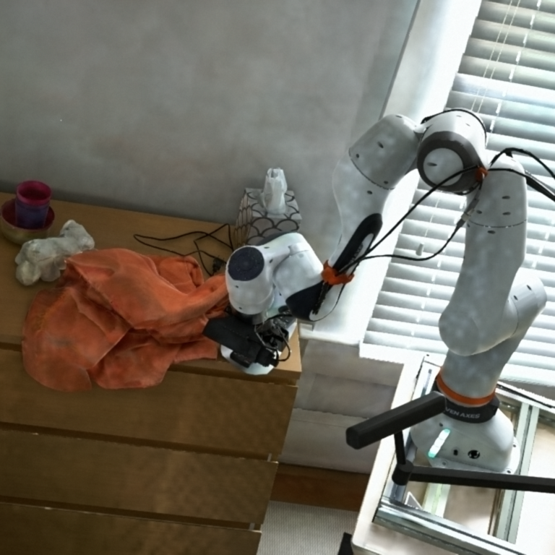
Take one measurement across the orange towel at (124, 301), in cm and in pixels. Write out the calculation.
Actual size ≈ 30.0 cm
Edges: (121, 248), (129, 387)
Apparent size = √((129 - 121)² + (387 - 248)²) = 139 px
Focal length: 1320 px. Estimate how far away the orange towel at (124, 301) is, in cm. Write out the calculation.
Distance from the camera = focal length · actual size / apparent size = 1320 · 30.0 / 139 = 284.9 cm
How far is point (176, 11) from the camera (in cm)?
276.5
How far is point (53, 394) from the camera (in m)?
2.756
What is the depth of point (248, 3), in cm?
275.3
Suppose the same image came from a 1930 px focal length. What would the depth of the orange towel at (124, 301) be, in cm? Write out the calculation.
Distance from the camera = focal length · actual size / apparent size = 1930 · 30.0 / 139 = 416.5 cm
